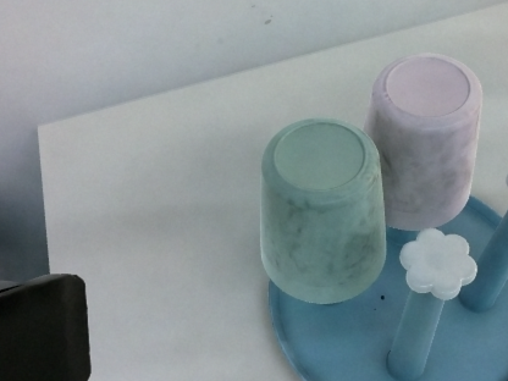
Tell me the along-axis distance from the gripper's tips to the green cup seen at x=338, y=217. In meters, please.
0.140 metres ahead.
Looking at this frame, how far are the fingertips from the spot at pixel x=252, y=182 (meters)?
I'd put it at 0.319 metres.
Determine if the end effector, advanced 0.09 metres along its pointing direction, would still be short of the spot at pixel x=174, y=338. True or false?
true
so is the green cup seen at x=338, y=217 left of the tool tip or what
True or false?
false
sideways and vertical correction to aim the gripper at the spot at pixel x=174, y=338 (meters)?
Move the gripper 0.094 metres left and 0.105 metres down.
